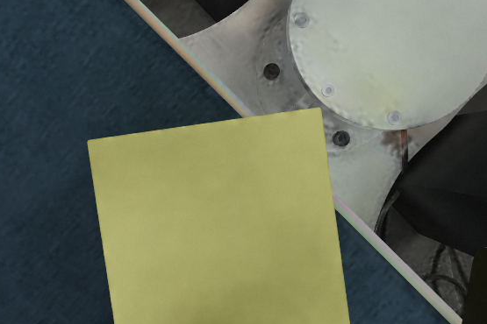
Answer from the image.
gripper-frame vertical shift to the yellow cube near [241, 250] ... 2.4 cm down
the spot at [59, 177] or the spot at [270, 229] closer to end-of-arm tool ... The spot at [270, 229]
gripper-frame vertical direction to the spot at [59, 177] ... Down
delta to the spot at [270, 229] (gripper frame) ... 1.6 cm to the right / 1.8 cm down / 5.8 cm forward
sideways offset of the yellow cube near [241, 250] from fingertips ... 0.7 cm to the right
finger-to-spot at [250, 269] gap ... 6.3 cm
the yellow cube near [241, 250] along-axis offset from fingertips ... 5.7 cm
